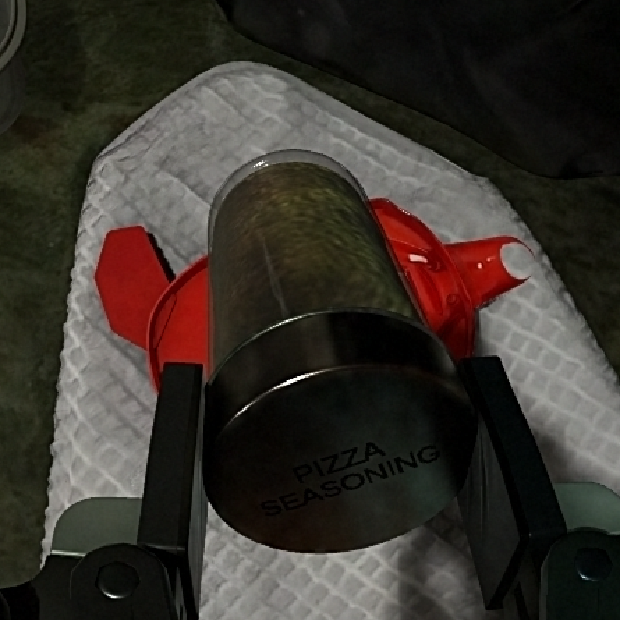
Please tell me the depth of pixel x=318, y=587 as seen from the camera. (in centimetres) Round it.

34 centimetres or so.

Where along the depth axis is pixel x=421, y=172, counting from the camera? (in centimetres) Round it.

Close to 42 centimetres.

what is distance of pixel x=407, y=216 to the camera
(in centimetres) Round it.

The camera is 39 centimetres from pixel x=407, y=216.

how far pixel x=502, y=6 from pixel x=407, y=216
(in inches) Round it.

Roughly 6 inches in a straight line.

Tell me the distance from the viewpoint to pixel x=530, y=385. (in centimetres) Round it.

I'd say 37 centimetres.

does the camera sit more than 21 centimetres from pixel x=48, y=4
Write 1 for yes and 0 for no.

1

